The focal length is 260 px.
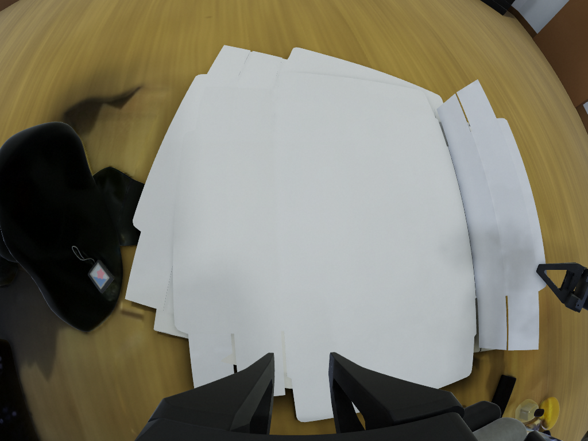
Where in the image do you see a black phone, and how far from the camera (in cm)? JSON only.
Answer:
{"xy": [505, 394], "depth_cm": 38.2}

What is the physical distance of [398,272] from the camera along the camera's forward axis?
40.7 cm

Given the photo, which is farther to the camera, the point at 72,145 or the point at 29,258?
the point at 72,145

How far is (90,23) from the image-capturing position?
491mm

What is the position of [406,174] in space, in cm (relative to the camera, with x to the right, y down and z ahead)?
(21.3, -8.8, 45.7)

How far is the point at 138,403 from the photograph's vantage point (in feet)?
0.98

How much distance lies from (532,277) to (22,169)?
2.835 ft

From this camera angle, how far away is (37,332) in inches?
11.27

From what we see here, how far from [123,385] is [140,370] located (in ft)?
0.17

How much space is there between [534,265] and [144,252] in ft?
2.07

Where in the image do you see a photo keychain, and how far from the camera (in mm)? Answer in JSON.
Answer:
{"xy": [103, 281], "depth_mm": 312}

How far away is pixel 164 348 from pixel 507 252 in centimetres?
60.2

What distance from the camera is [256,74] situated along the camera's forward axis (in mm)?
469

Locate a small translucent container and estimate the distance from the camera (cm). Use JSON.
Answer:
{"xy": [521, 405], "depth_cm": 37.4}

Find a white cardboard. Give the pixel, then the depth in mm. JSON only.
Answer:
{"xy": [366, 231], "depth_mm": 417}

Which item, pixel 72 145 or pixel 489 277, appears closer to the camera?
pixel 72 145

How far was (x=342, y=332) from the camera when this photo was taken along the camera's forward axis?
0.37 m

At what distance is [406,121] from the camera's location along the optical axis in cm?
49.3

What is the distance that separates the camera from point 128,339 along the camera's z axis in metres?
0.33

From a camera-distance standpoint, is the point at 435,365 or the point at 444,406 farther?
the point at 435,365

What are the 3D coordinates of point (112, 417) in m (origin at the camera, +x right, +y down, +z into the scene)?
(-0.315, 0.342, 0.278)
